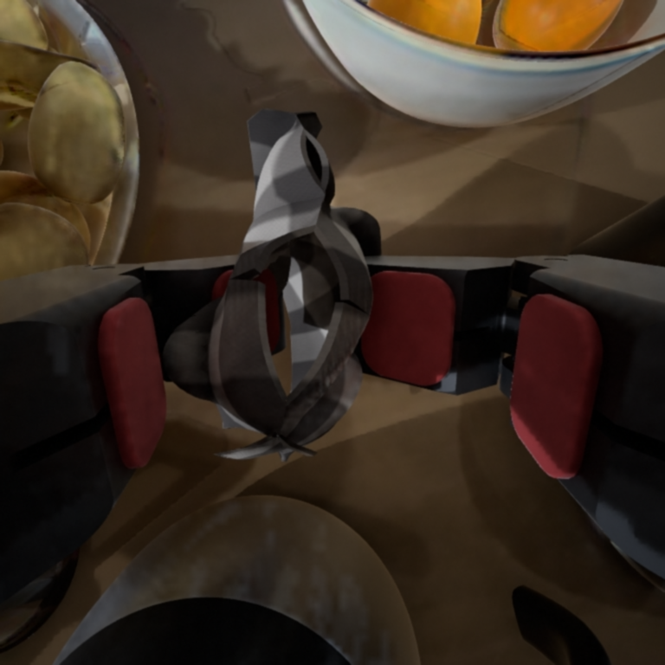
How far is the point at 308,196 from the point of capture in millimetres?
106

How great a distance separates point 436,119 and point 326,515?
217 millimetres

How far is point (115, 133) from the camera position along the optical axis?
0.176 meters

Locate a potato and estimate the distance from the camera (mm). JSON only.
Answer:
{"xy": [92, 147], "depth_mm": 171}

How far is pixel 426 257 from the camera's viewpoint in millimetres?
133

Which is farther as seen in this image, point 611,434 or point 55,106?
point 55,106

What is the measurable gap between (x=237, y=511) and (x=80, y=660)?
6.5 cm

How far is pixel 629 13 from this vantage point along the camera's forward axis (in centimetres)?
22.2

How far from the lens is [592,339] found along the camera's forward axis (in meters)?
0.062

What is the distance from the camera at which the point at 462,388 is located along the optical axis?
0.113 m

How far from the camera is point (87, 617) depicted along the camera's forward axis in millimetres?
127

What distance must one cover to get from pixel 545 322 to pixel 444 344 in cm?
3.4

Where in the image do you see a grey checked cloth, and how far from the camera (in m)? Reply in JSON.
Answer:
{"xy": [324, 356], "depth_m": 0.083}

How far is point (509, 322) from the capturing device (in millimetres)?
110

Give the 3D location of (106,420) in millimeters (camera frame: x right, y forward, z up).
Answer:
(-42, 69, -16)

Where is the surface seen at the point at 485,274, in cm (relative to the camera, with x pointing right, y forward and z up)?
(4.3, 10.5, 1.6)

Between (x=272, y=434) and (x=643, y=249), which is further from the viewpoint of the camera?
(x=643, y=249)

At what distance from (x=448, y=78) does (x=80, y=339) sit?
17.9cm
